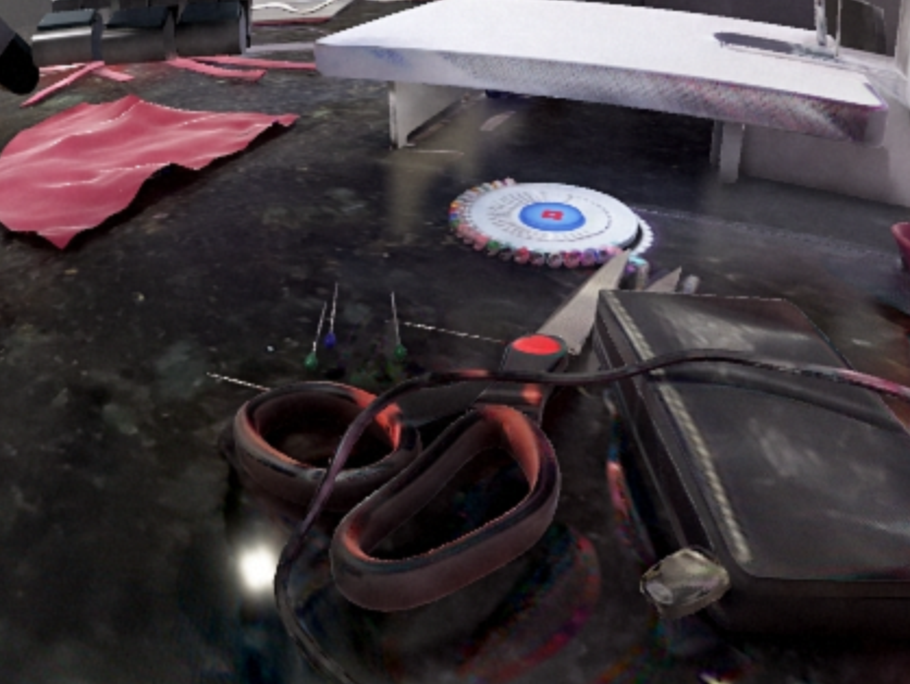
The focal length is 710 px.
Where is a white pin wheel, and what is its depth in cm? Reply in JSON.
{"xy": [488, 214], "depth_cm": 29.2}
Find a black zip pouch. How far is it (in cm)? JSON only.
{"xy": [817, 550], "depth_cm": 10.7}
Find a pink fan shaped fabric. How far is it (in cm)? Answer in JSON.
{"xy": [68, 197], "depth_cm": 34.4}
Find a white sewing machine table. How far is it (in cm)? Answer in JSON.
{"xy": [456, 53], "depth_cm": 30.2}
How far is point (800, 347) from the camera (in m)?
0.16
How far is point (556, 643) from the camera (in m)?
0.12
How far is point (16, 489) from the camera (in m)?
0.17
